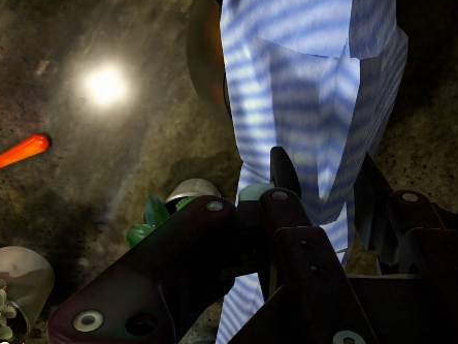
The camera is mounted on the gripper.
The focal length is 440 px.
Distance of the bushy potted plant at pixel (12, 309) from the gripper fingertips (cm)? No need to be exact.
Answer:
My estimate: 39 centimeters.
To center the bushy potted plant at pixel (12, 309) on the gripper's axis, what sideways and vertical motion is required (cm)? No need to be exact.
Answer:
It's 25 centimeters to the left and 24 centimeters down.
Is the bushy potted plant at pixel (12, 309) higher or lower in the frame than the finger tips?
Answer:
The bushy potted plant at pixel (12, 309) is lower in the frame.
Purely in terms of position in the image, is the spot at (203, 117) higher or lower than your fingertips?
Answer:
The spot at (203, 117) is higher in the image.
